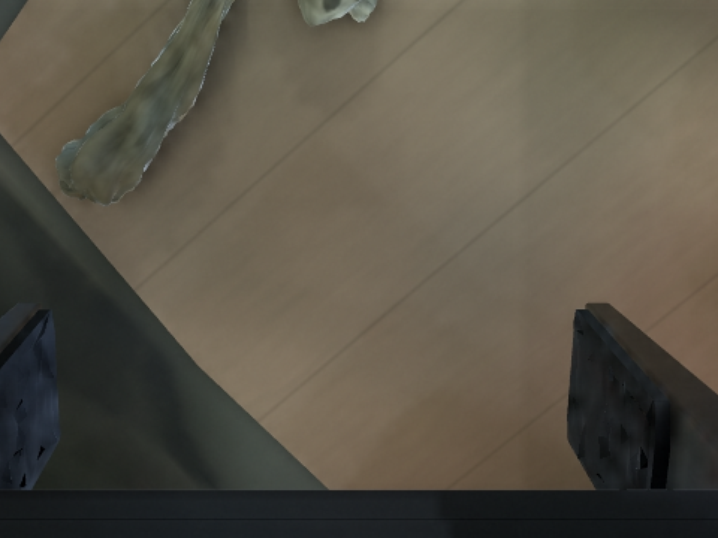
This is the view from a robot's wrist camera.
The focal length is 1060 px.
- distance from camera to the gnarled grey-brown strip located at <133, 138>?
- 539 millimeters
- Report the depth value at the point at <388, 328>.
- 610 millimeters
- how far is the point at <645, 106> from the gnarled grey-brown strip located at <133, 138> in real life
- 278 millimeters
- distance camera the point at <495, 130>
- 589 millimeters
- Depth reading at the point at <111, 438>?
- 622 millimeters
